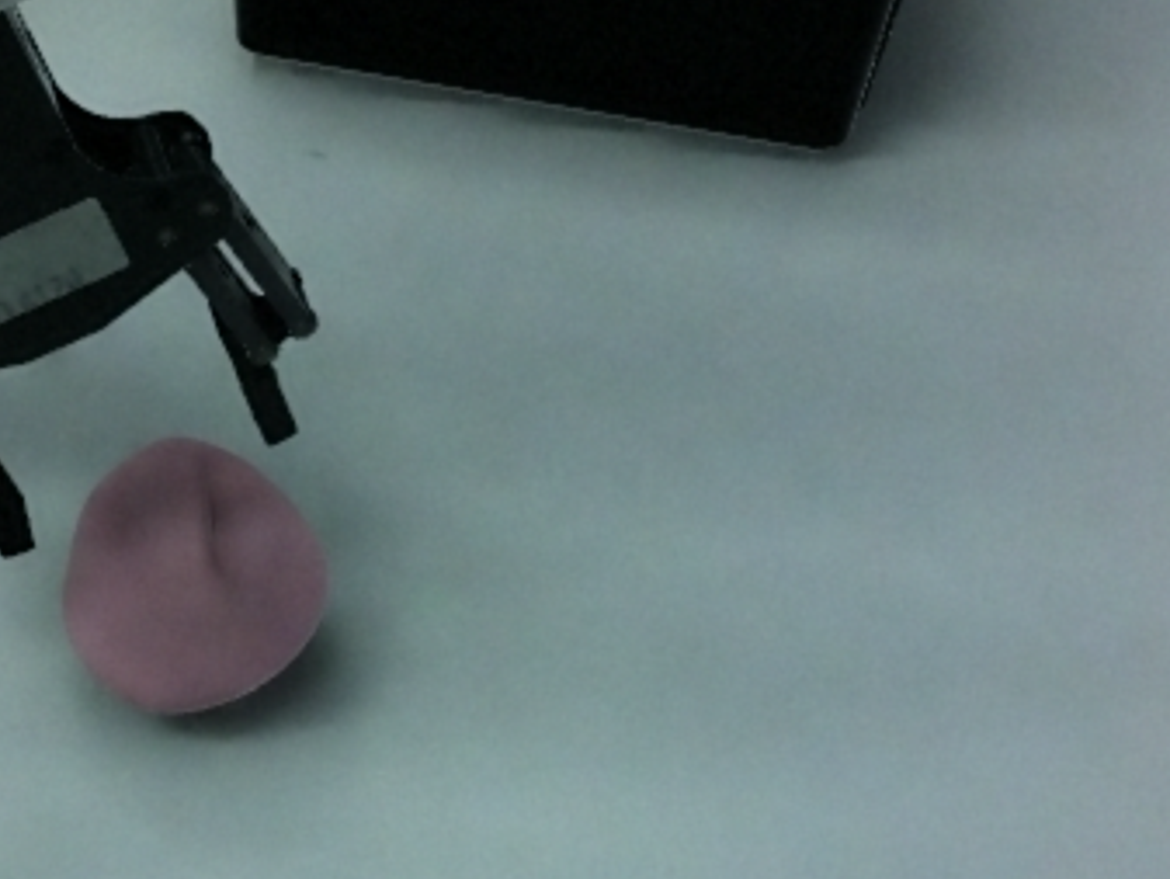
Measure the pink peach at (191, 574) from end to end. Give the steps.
Real span ≈ 6.5 cm
Edge pixels: (90, 676), (277, 490)
Span in the image = √((277 − 90)² + (676 − 490)²) = 264 px
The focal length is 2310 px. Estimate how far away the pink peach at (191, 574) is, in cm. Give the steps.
Depth = focal length × real span / span in the image = 2310 × 6.5 / 264 = 56.9 cm
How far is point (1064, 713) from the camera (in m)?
0.571
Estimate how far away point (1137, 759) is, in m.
0.561
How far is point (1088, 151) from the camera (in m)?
0.732
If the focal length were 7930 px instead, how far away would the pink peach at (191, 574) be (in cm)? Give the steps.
Depth = focal length × real span / span in the image = 7930 × 6.5 / 264 = 195.2 cm
